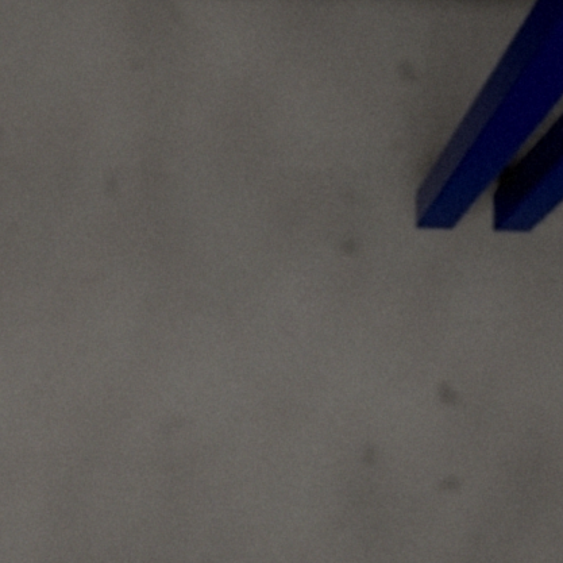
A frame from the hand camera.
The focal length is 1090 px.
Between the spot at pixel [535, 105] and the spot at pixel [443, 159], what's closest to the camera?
the spot at pixel [535, 105]
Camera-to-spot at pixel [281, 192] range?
115.2 centimetres
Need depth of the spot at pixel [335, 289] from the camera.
113.2 centimetres
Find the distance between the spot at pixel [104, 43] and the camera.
117.5 centimetres
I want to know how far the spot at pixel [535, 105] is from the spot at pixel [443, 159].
19.7 centimetres
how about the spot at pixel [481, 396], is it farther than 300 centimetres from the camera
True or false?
false
